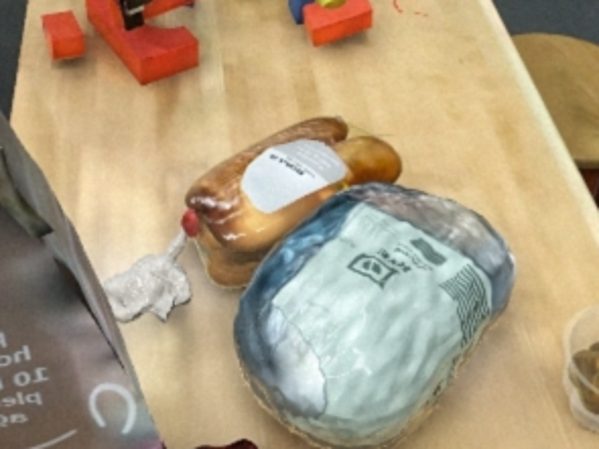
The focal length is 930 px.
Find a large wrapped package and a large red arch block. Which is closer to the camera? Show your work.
Large wrapped package: pixel (325, 324), depth ≈ 68.1 cm
Large red arch block: pixel (157, 47), depth ≈ 104.5 cm
Comparison: 68.1 < 104.5
Answer: large wrapped package
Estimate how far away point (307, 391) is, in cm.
65.8
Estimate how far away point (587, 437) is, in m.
0.740
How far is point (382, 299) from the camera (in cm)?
70.1
